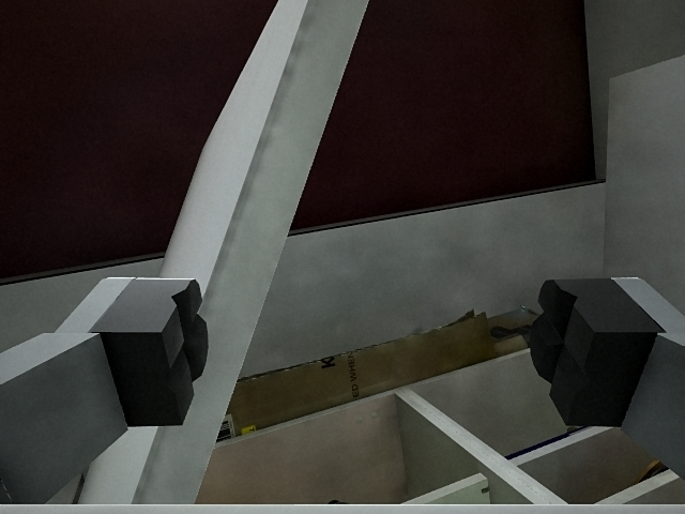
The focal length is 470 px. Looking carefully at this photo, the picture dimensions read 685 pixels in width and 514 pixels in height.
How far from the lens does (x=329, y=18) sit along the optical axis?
0.456 feet

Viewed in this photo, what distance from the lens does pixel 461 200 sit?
5.478ft

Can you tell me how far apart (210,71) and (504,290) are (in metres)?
1.153

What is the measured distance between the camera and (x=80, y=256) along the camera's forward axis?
1275 mm

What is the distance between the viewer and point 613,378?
0.220ft

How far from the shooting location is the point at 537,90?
5.715ft

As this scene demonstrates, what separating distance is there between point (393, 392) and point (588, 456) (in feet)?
1.201

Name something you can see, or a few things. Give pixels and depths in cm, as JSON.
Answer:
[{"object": "cardboard", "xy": [331, 386], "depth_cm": 94.8}]

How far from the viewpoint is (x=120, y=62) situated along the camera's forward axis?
49.98 inches

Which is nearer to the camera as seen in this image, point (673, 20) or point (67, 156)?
point (67, 156)

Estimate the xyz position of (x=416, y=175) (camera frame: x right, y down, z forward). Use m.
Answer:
(0.253, -0.278, 1.601)

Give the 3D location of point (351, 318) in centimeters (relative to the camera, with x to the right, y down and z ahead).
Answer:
(2.7, 18.4, 140.5)

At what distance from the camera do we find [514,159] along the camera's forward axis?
68.17 inches

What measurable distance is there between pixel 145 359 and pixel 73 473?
18 millimetres

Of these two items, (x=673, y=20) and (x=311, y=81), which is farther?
(x=673, y=20)

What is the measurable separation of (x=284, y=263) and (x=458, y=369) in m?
0.554

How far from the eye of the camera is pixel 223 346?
13.8 cm

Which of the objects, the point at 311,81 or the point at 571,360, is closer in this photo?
the point at 571,360
